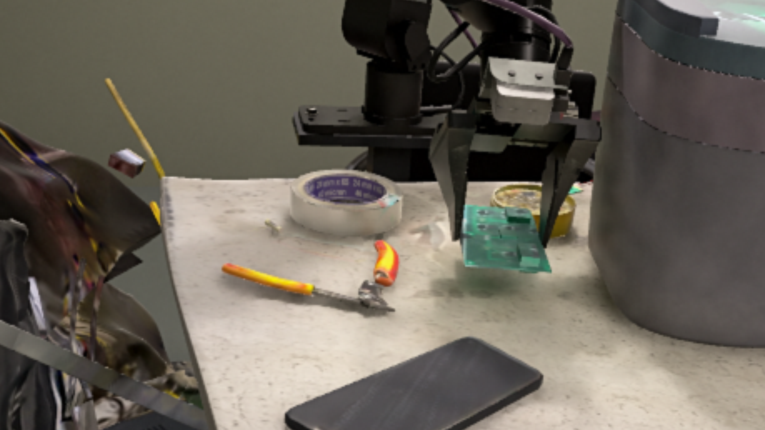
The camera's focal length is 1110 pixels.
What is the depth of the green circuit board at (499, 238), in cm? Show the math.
True size ≈ 6.8 cm
Edge pixels: (460, 237), (539, 240)
Size in pixels = √((539 − 460)² + (240 − 237)²) = 79 px
Depth = focal length × true size / size in pixels = 1110 × 6.8 / 79 = 95.5 cm
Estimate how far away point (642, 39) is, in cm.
85.2
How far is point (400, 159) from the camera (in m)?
1.24
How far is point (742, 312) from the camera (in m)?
0.86
